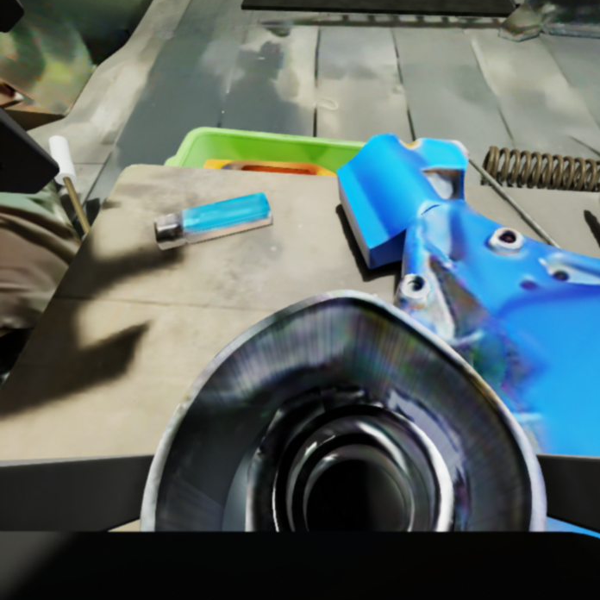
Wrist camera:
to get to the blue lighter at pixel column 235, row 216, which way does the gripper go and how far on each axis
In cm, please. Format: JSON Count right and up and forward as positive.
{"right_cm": -6.6, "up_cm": 9.4, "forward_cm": 16.8}

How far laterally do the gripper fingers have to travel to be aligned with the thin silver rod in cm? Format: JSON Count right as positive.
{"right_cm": 14.0}

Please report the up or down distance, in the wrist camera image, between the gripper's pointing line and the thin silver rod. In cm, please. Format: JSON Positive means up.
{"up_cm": 8.6}

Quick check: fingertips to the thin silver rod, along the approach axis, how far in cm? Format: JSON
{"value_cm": 17.1}

